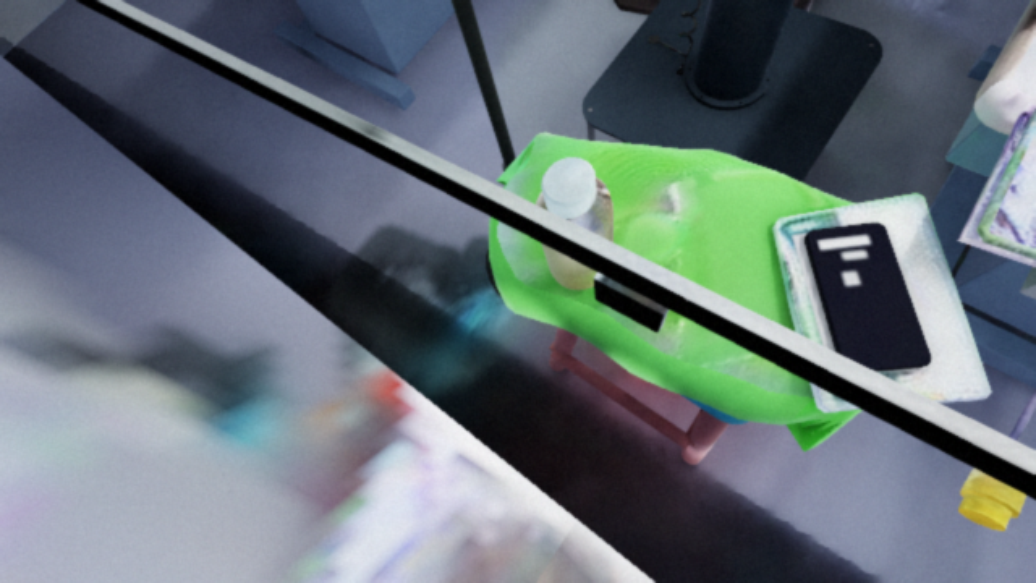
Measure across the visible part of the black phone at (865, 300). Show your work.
Real size: about 15.2 cm
Edge pixels: (841, 226), (889, 370)
Size in the image = sqrt((889 - 841)^2 + (370 - 226)^2) = 152 px
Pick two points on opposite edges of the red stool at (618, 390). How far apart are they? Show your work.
Real size: about 36.0 cm
Edge pixels: (552, 352), (712, 445)
Size in the image = sqrt((712 - 552)^2 + (445 - 352)^2) = 185 px
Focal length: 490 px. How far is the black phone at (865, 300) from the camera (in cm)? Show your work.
Distance = focal length * real size / size in the image = 490 * 15.2 / 152 = 49.0 cm
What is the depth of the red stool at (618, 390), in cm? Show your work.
Distance = focal length * real size / size in the image = 490 * 36.0 / 185 = 95.4 cm
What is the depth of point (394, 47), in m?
1.51
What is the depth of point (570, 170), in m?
0.41
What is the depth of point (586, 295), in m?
0.58
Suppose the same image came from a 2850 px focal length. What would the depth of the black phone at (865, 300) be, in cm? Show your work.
Distance = focal length * real size / size in the image = 2850 * 15.2 / 152 = 285.0 cm
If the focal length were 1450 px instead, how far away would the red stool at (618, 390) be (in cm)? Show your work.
Distance = focal length * real size / size in the image = 1450 * 36.0 / 185 = 282.2 cm
